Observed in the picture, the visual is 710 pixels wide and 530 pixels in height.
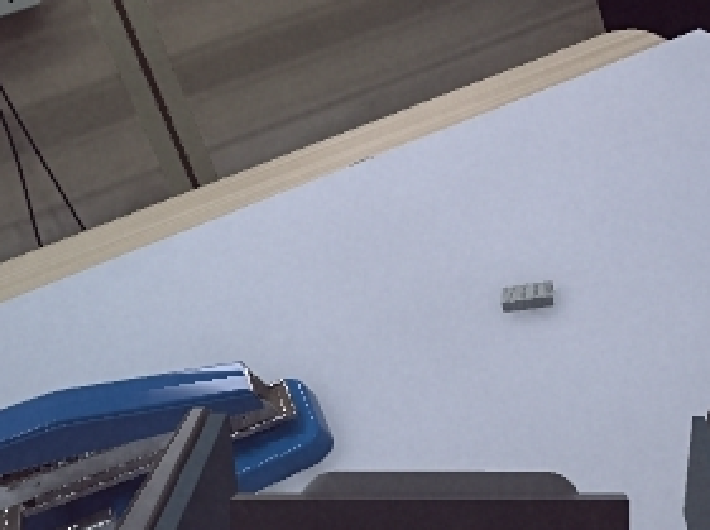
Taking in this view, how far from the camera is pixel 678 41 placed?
64.3cm

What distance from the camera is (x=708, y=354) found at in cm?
38.0

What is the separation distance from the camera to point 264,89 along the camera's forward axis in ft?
5.714

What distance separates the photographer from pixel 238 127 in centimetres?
175.8

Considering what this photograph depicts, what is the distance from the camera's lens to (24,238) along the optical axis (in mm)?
1730

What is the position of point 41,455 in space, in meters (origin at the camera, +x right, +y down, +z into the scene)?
(-0.114, 0.071, 0.377)

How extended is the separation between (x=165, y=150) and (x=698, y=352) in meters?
1.445

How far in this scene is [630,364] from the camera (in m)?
0.389

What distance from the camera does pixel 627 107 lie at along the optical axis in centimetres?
58.2

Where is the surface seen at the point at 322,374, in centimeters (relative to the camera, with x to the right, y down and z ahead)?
(-1.4, 5.0, 44.4)

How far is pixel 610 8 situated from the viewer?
1.657 metres

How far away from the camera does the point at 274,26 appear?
5.579ft

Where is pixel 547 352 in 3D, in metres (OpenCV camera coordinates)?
(0.083, 0.038, 0.411)

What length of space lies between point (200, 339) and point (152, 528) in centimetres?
36.0
